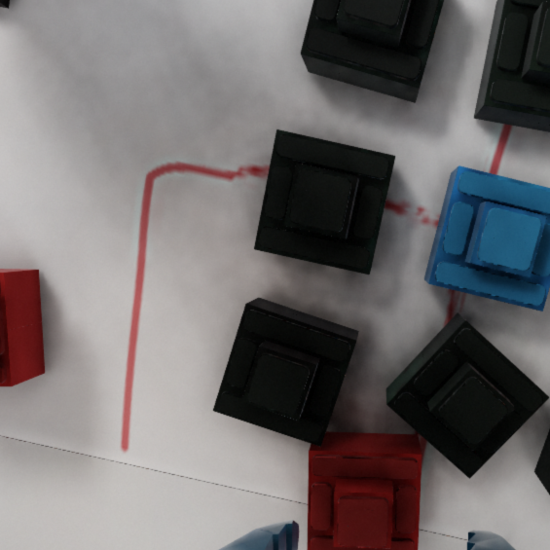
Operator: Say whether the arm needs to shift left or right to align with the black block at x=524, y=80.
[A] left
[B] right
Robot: B
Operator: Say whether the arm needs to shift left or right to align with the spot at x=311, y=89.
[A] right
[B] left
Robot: B
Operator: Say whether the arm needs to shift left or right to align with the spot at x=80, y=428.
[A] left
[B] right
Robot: A
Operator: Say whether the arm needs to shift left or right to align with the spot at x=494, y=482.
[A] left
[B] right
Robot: B
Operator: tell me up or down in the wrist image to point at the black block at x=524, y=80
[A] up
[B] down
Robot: A
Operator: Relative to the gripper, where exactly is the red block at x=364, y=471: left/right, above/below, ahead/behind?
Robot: right by 0.1 in, up by 0.3 in, forward by 0.6 in
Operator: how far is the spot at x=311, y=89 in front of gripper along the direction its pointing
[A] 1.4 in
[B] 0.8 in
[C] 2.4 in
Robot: A
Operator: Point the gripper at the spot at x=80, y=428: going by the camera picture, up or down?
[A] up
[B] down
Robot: A
